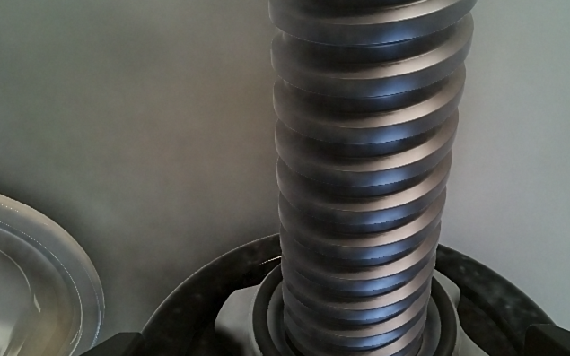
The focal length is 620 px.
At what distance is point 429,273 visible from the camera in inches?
3.72

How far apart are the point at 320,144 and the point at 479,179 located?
9.5 centimetres

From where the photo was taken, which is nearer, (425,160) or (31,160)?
(425,160)

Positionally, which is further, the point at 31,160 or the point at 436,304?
the point at 31,160

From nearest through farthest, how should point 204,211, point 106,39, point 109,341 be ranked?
point 109,341 → point 106,39 → point 204,211

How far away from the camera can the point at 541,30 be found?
143 mm

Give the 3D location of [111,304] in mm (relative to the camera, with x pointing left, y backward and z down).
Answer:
(46, -165, 34)

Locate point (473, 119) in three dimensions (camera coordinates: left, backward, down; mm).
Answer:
(-45, -152, -14)

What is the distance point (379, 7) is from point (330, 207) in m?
0.027

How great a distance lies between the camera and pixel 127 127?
140mm

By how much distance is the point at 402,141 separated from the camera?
0.075m

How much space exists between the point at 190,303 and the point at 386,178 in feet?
0.236

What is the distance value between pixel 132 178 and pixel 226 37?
41 mm

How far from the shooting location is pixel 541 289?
0.601 ft

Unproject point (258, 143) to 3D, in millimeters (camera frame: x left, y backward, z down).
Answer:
(6, -147, -8)

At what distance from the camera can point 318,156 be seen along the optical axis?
7.8 centimetres

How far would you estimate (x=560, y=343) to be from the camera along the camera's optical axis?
0.316ft

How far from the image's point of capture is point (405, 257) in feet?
0.290

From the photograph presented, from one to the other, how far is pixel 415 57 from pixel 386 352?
51 mm

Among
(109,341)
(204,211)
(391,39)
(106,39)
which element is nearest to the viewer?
(391,39)

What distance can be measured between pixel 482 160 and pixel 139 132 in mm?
85

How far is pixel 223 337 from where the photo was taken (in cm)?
12.0

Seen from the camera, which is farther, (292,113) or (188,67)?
(188,67)
